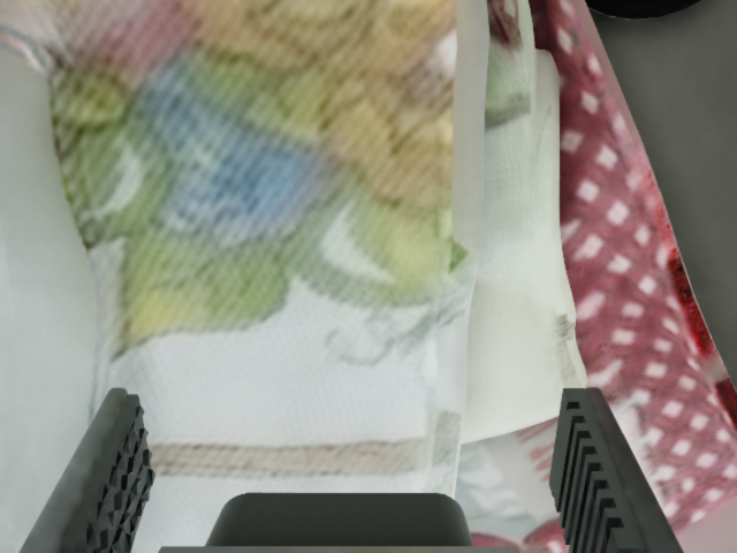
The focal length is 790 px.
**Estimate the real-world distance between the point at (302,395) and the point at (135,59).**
7.7 centimetres.

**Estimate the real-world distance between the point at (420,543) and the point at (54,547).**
7.4 centimetres.

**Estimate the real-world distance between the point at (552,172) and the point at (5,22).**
11.6 centimetres.

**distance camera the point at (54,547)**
11.7 centimetres.

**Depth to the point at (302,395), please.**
17.3 centimetres.

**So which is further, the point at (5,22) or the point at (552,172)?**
The point at (552,172).

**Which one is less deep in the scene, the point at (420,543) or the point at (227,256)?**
The point at (420,543).

